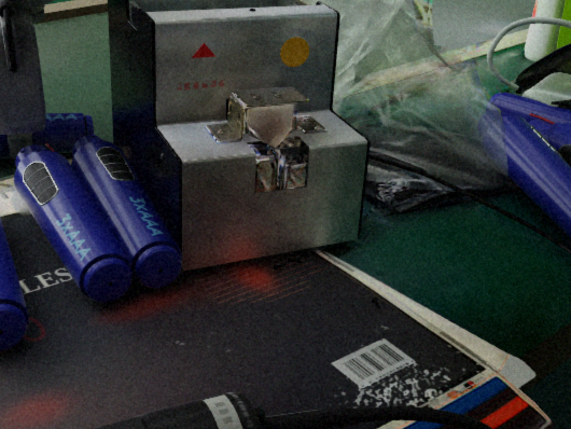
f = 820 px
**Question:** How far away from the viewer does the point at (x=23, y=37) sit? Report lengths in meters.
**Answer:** 0.556

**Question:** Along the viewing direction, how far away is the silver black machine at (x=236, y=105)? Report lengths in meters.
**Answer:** 0.506

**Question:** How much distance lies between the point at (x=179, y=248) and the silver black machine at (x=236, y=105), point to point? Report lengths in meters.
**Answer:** 0.095

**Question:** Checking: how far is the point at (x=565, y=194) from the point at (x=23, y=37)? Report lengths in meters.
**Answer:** 0.387

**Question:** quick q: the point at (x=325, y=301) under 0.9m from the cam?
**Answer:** yes

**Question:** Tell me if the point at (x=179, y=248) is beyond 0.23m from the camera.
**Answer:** yes

